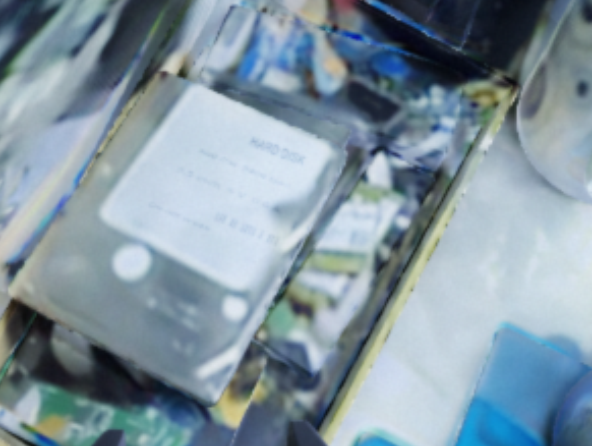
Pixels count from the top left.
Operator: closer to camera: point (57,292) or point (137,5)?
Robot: point (57,292)
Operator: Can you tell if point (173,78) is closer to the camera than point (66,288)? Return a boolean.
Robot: false
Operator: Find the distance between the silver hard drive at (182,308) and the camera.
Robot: roughly 187 mm
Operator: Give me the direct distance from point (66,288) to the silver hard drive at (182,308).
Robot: roughly 34 mm
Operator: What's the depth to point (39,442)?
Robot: roughly 186 mm
